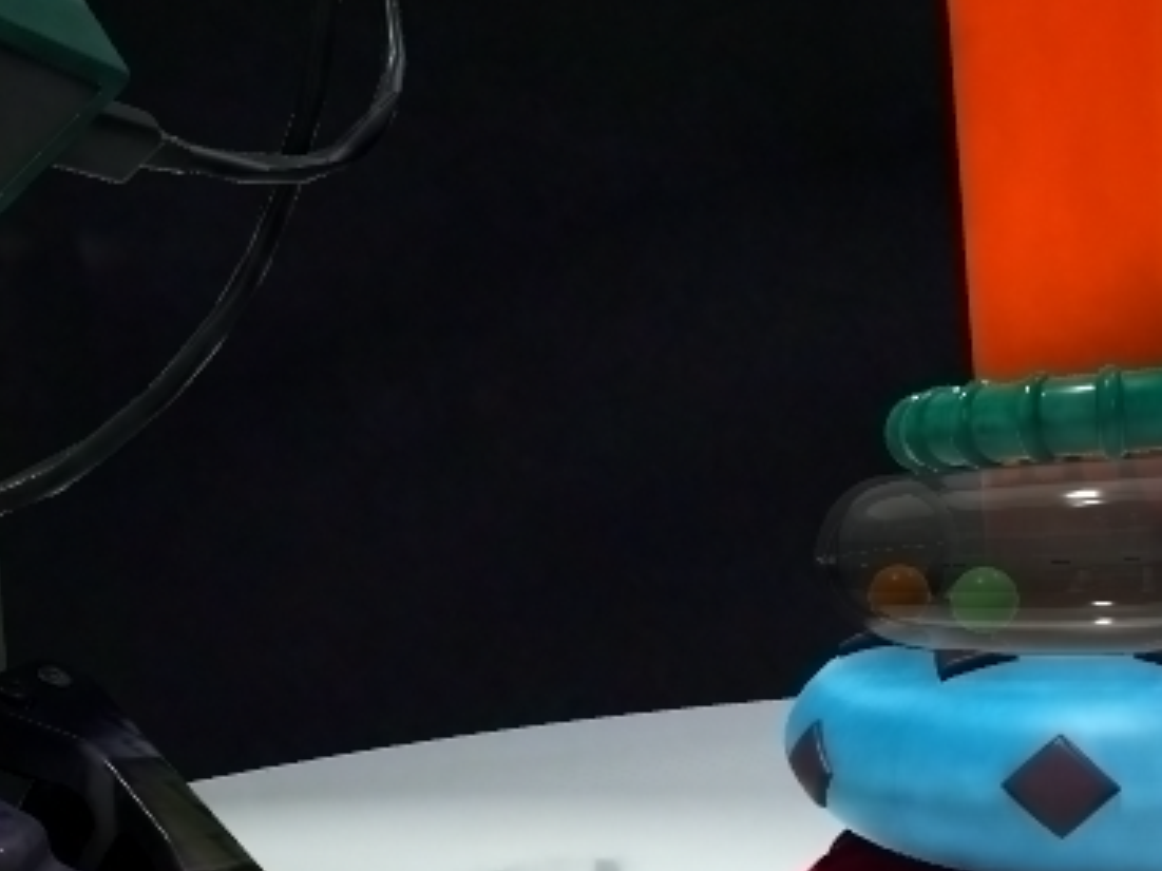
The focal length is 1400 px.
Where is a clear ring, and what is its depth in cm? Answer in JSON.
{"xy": [1065, 578], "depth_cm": 15.2}
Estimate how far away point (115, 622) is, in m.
1.136
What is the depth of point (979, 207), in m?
0.183
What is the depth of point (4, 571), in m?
1.093
